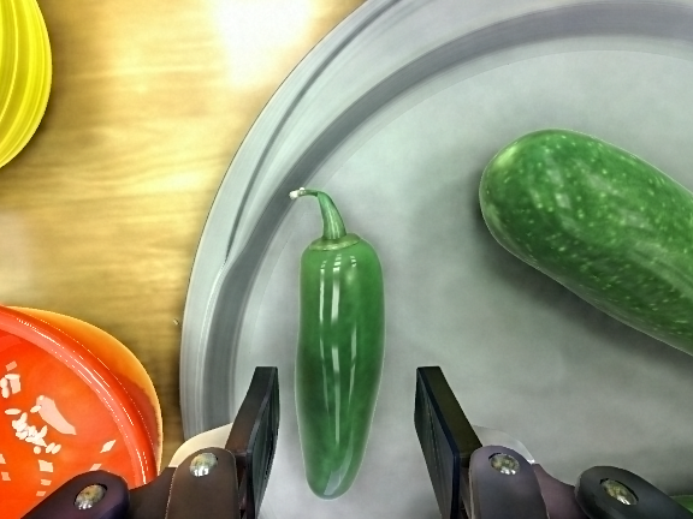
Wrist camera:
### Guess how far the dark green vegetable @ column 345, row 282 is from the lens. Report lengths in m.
About 0.12 m from the camera.

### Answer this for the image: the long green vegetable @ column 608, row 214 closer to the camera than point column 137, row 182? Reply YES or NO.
YES

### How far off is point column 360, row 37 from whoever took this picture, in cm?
It's 13 cm away.

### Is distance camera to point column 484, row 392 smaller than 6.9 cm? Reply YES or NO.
NO

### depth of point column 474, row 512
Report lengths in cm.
About 6 cm.

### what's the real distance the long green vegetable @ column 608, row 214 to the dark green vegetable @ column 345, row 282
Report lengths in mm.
Estimated: 76 mm.

